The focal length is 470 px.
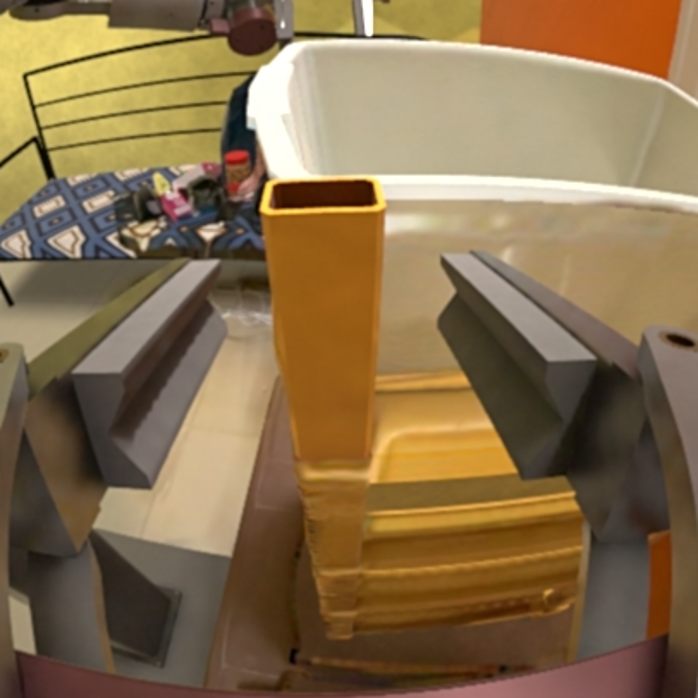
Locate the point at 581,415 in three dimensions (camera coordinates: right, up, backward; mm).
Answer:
(32, -9, -59)

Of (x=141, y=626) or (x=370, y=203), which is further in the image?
(x=141, y=626)

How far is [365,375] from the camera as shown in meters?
0.166

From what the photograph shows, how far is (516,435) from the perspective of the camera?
67 mm

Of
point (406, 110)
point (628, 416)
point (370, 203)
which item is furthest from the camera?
point (406, 110)

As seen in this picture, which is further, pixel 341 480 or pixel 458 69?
pixel 458 69

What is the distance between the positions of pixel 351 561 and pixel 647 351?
305 millimetres

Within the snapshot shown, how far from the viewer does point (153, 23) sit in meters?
0.476

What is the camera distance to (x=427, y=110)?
0.335 metres

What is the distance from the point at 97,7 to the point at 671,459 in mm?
687

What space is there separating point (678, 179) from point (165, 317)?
420 millimetres

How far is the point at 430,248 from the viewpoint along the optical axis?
0.178 meters

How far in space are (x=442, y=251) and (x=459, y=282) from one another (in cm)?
8.9

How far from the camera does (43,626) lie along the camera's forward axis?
3.9 cm

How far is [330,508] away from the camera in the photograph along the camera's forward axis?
242 millimetres

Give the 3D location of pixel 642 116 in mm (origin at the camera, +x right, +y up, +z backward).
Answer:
(272, 211, -334)

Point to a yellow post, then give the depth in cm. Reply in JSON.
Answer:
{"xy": [306, 257], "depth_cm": 12.9}

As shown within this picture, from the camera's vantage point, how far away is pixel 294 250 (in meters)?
0.127
